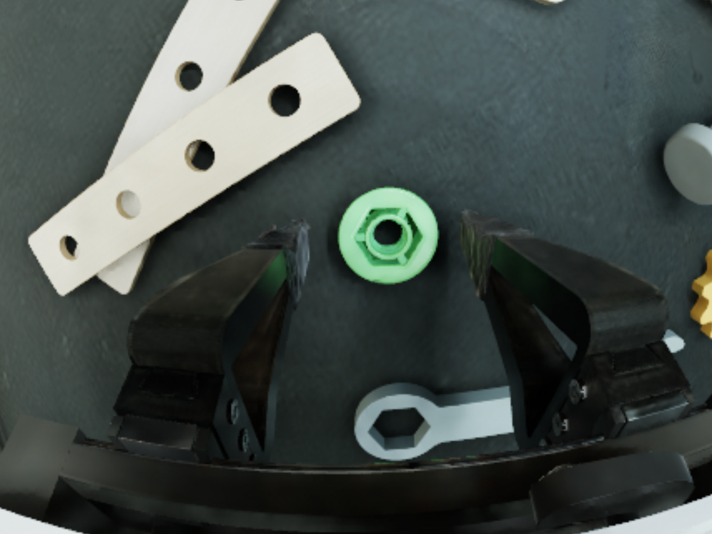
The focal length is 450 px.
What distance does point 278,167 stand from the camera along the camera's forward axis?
0.520 feet

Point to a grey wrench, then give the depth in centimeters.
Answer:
(448, 423), 18.5 centimeters

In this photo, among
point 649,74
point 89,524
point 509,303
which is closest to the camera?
point 89,524

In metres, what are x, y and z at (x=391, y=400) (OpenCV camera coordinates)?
(0.015, 0.055, 0.181)

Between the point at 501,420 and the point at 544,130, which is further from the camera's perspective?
the point at 501,420

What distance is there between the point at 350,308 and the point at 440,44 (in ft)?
0.346

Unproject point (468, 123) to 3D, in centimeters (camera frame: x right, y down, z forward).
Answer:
(4.1, -5.1, 15.3)

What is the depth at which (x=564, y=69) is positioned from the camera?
14.5cm

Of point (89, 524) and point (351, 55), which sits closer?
point (89, 524)

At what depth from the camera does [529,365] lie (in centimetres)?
11.1

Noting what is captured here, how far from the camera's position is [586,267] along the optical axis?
0.092m

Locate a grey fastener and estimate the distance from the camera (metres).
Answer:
(692, 167), 0.138 metres

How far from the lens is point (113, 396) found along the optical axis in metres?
0.197

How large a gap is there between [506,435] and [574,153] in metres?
0.132

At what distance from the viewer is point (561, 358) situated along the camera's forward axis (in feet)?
0.366

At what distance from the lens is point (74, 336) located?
0.609 feet

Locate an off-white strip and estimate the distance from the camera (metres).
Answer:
[230, 110], 0.141 metres

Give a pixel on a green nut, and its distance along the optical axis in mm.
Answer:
[391, 270], 157 mm

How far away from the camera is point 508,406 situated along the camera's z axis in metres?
0.183

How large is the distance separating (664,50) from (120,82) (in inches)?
8.82

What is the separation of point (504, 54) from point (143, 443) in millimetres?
160
